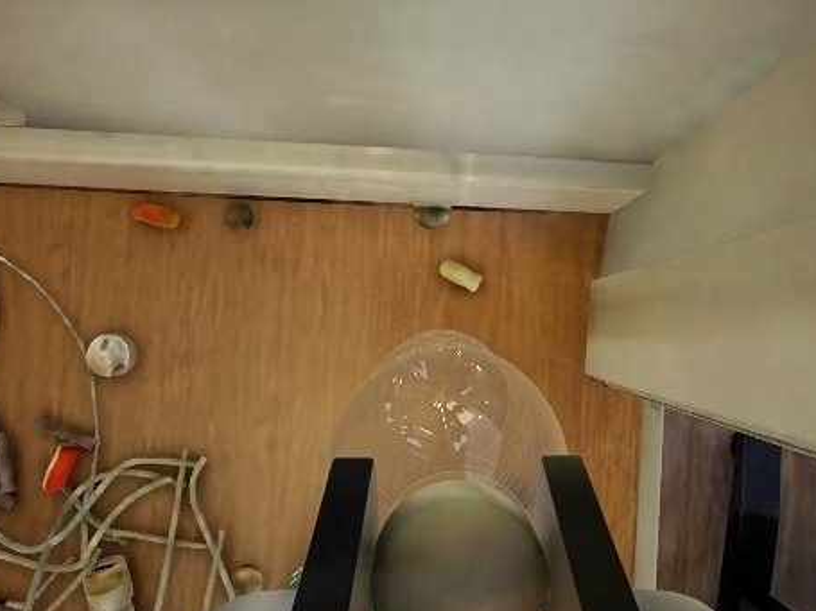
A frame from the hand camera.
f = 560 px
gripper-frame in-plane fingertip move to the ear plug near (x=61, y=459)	22.2 centimetres to the left / 13.2 centimetres down
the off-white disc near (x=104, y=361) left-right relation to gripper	left
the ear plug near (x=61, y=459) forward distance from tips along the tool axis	18.5 centimetres
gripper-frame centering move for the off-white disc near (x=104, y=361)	19.8 centimetres to the left / 8.0 centimetres down
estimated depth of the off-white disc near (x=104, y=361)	32.8 centimetres
